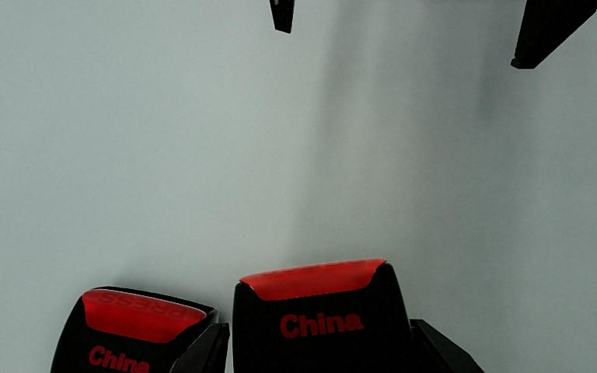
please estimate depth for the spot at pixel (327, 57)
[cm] 17.8 cm
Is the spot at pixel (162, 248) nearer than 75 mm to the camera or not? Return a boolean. False
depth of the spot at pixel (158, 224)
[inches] 6.1 in
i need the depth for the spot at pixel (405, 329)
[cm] 8.6 cm
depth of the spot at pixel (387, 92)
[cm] 17.5 cm
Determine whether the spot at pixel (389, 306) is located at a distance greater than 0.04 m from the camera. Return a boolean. True
